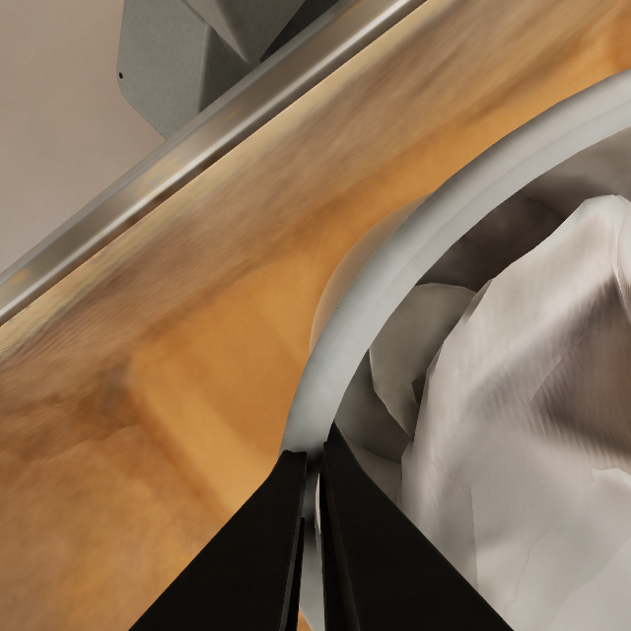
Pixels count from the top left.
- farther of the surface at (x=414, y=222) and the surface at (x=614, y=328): surface at (x=614, y=328)
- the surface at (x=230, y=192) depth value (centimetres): 11
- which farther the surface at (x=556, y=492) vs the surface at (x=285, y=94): surface at (x=556, y=492)
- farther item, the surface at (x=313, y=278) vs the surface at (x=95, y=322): surface at (x=313, y=278)
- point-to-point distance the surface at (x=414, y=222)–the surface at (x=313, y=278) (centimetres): 17
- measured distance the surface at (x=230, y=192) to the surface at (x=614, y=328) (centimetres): 15
